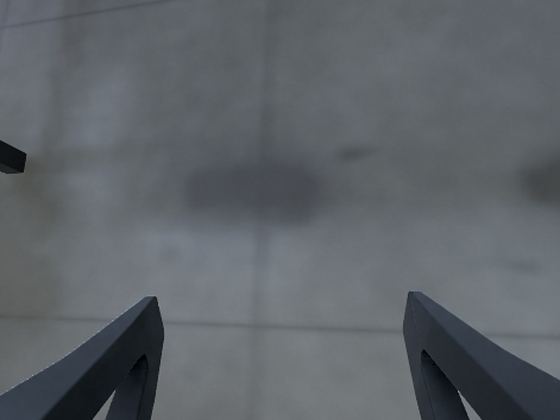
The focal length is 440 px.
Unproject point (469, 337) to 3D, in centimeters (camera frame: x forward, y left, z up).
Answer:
(8.4, -3.6, -2.4)

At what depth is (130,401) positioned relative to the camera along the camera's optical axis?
0.10 metres

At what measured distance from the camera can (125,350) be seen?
90 mm

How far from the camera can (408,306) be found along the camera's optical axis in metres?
0.11

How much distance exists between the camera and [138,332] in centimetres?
9.7

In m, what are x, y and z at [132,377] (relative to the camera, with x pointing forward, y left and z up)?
(0.102, 0.035, -0.040)

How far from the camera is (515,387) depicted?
67mm

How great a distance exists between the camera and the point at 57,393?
0.221ft

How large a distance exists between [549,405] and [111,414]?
86mm

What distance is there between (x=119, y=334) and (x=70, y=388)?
19mm

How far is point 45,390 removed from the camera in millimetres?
68

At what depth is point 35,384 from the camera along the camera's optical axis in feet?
0.23

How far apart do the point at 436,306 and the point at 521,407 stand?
0.04 metres

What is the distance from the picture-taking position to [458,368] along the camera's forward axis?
82 millimetres

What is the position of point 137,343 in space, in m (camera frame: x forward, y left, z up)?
(0.096, 0.032, -0.030)
